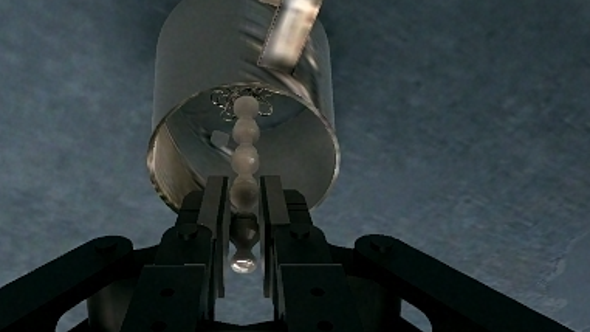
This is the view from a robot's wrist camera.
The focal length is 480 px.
The range from the camera to the spot at pixel (172,61) is sixteen centimetres.
The range from the camera to the spot at pixel (414,255) is eleven centimetres.
The range from the camera to the beaded rod located at (245,225) is fifteen centimetres.
The range from the camera to the spot at pixel (386,0) is twenty centimetres.
The range from the camera to the spot at pixel (44,295) is nine centimetres.
The range from the camera to the spot at pixel (333,205) is twenty-eight centimetres.
In the real scene, the spot at pixel (10,255) and the beaded rod located at (245,225) are separated by twenty-one centimetres, point to point.
The spot at pixel (158,14) lies at roughly twenty centimetres from the camera.
